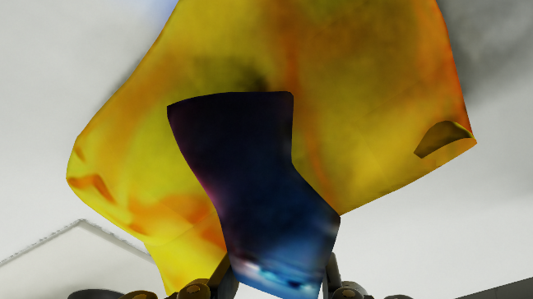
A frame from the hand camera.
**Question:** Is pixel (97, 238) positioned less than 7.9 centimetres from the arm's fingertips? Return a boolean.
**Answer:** False

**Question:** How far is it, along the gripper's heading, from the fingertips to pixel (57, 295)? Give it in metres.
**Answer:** Looks like 0.093 metres.

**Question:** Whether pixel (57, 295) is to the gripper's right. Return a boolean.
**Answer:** False

